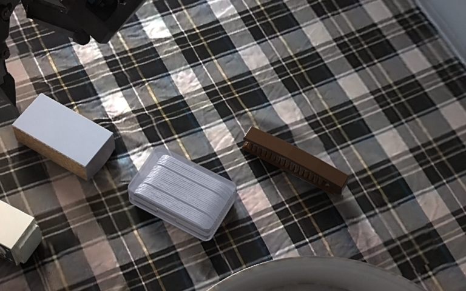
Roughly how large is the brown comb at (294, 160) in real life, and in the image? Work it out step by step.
True size: about 9.6 cm
Edges: (244, 135), (345, 186)
Apparent size = sqrt((345 - 244)^2 + (186 - 135)^2) = 113 px
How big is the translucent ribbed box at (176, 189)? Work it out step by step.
True size: about 8.1 cm
Edges: (138, 170), (225, 215)
Apparent size = sqrt((225 - 138)^2 + (215 - 170)^2) = 98 px
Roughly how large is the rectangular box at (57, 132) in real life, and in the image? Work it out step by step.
True size: about 8.2 cm
Edges: (23, 112), (106, 160)
Apparent size = sqrt((106 - 23)^2 + (160 - 112)^2) = 96 px
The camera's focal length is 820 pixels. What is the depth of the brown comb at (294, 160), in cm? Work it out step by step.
Depth = focal length * true size / apparent size = 820 * 9.6 / 113 = 69.7 cm
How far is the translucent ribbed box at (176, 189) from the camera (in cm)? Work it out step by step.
Depth = focal length * true size / apparent size = 820 * 8.1 / 98 = 67.8 cm
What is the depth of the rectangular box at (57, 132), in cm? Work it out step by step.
Depth = focal length * true size / apparent size = 820 * 8.2 / 96 = 70.0 cm
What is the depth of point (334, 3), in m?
0.81
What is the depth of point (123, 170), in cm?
69.8
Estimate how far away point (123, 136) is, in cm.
71.6
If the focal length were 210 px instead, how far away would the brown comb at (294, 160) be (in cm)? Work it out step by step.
Depth = focal length * true size / apparent size = 210 * 9.6 / 113 = 17.8 cm
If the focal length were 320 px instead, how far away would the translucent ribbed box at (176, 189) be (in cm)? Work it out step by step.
Depth = focal length * true size / apparent size = 320 * 8.1 / 98 = 26.4 cm
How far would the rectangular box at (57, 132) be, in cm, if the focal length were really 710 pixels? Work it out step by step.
Depth = focal length * true size / apparent size = 710 * 8.2 / 96 = 60.6 cm
